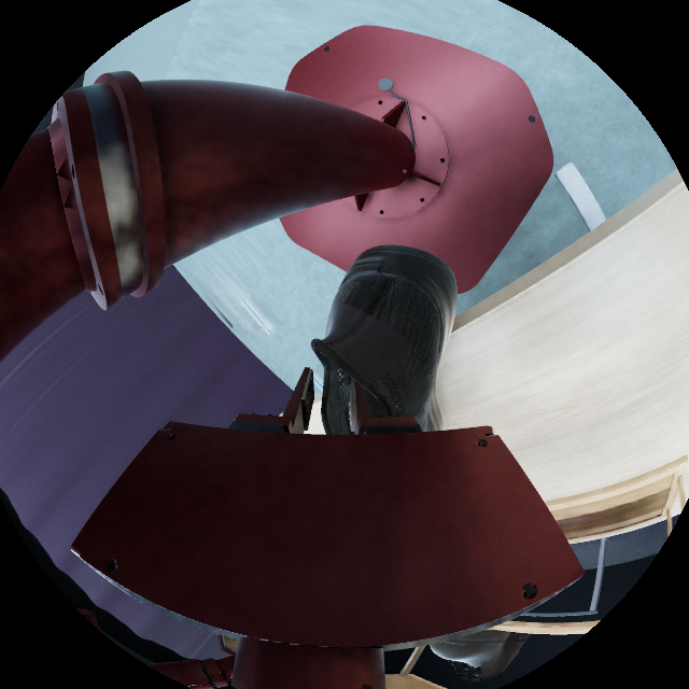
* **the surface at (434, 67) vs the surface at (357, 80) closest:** the surface at (434, 67)
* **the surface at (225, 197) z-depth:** 116 mm
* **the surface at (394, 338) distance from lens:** 123 mm
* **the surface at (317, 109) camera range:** 147 mm
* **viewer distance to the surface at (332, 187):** 213 mm
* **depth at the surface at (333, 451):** 85 mm
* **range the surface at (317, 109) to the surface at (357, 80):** 356 mm
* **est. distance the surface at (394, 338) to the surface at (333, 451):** 62 mm
